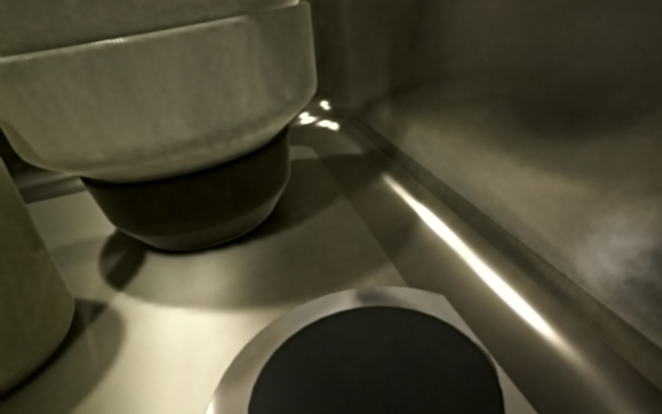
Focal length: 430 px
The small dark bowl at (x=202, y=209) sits 8.4 inches from the camera.
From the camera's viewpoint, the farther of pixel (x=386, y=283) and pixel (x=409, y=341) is pixel (x=386, y=283).
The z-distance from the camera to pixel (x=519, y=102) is 6.2 inches.
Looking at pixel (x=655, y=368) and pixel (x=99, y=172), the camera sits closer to pixel (x=655, y=368).
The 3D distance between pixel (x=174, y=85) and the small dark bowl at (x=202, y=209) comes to 2.7 inches.
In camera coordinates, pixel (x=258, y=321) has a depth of 7.1 inches.
